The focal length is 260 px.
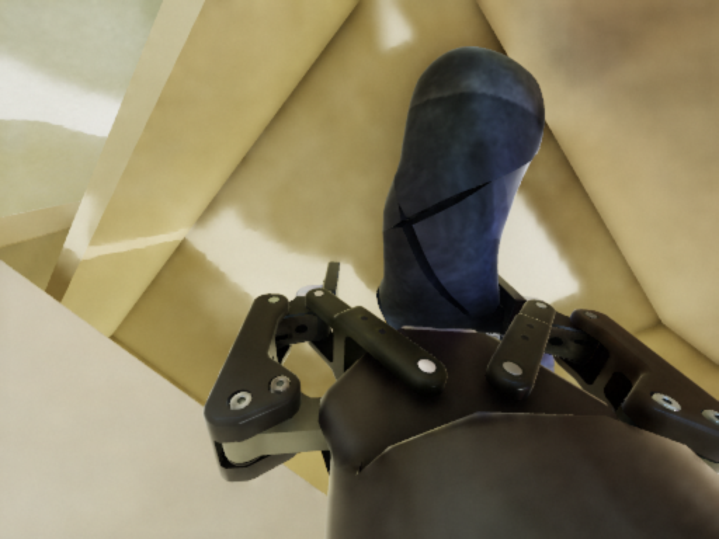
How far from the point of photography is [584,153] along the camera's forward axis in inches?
5.65

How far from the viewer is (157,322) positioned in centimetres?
31.6

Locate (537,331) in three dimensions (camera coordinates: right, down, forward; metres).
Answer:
(0.062, 0.022, 0.090)

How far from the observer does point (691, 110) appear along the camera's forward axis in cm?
7.6

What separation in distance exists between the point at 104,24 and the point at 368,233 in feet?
0.780

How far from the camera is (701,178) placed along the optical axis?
88mm

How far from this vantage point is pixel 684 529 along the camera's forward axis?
0.090 ft

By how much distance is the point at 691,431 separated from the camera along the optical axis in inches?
2.60

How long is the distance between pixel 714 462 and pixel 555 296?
6.37 inches

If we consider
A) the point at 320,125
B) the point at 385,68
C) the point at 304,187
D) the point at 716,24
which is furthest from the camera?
the point at 304,187

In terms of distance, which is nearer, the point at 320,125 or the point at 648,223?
the point at 648,223

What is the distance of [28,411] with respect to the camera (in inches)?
3.95

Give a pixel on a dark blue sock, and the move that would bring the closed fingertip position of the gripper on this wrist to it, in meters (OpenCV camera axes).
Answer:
(487, 134), offset (0.024, -0.058, -0.062)

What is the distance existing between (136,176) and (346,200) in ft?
0.413

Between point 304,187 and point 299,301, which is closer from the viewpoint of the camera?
point 299,301

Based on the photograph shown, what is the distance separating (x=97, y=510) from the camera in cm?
10.0

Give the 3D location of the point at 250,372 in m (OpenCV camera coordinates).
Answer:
(-0.031, 0.029, 0.073)

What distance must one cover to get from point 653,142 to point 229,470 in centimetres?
17.8
